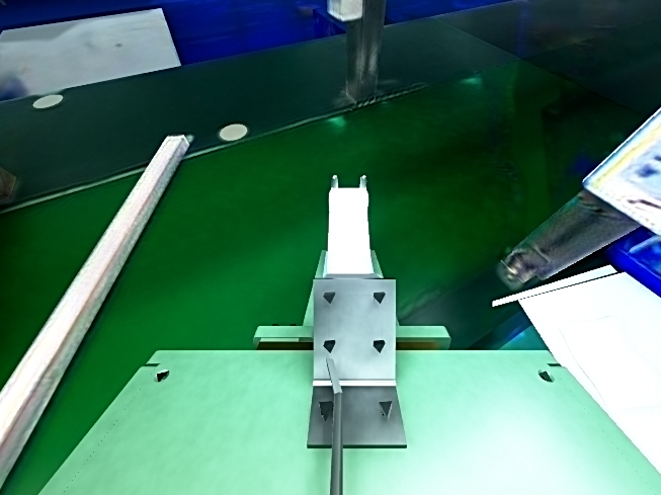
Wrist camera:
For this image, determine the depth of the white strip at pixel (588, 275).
25.7 centimetres
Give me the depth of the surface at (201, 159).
38.8 centimetres
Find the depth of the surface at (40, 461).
21.4 centimetres
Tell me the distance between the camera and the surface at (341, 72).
52.0 centimetres
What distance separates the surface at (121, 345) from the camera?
25.4 centimetres
